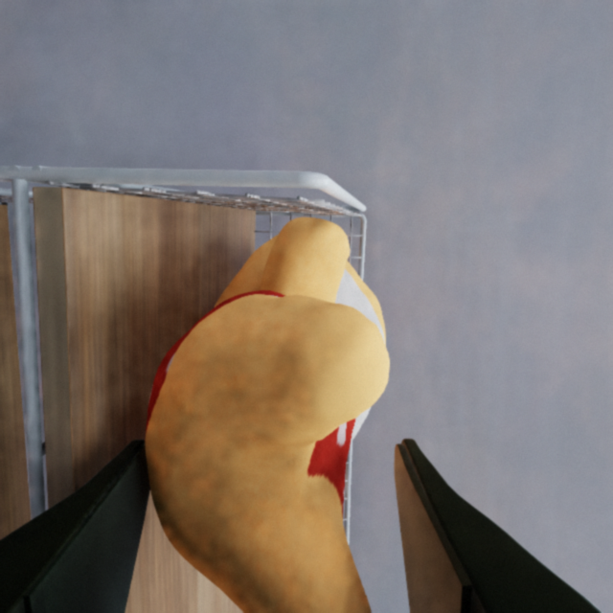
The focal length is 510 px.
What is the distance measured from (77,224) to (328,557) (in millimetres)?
107

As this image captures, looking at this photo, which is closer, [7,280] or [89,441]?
[89,441]

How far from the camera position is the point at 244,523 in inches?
5.02

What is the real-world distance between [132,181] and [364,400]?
7.8cm

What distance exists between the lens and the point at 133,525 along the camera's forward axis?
0.142 meters

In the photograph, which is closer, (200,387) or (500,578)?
(500,578)

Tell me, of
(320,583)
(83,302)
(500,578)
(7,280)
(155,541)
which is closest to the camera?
(500,578)

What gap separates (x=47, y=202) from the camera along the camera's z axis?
0.130 m

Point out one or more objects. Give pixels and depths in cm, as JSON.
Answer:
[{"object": "yellow stuffed toy", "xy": [238, 383], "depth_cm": 11.9}]

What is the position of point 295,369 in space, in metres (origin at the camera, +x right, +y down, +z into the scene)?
(-0.002, 0.014, 0.111)

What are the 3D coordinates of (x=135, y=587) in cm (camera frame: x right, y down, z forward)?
(-6.2, 10.1, 18.3)

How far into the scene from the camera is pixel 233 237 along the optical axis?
271 millimetres

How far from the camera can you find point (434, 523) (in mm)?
115

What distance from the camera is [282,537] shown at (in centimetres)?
12.5

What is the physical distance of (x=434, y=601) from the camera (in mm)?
115

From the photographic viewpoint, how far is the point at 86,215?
5.49 inches

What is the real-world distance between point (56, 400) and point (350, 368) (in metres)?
0.083

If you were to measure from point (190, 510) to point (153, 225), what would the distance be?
0.318 feet
